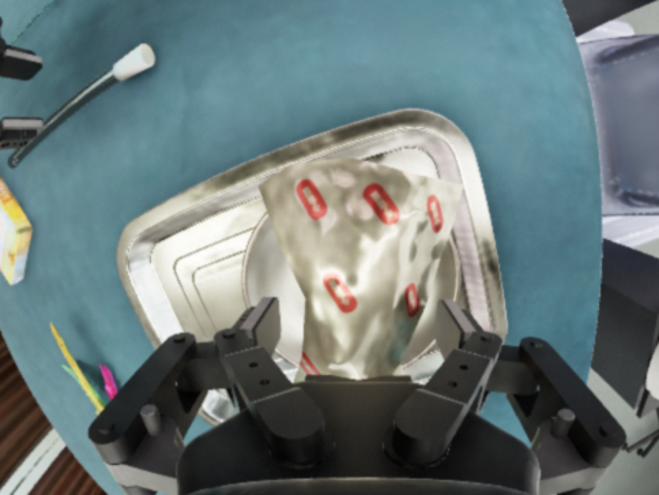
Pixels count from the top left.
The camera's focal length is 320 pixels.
the stick @ <83, 100> lateral side relative to the gripper: left
left-right and up-down from the tool axis to the yellow packet @ <15, 232> (inches; positive means right and up): (-12.4, 2.1)
required lateral move for the colourful feather shuttlecock @ <90, 389>: left
the stick @ <83, 100> camera depth (inches): 5.6
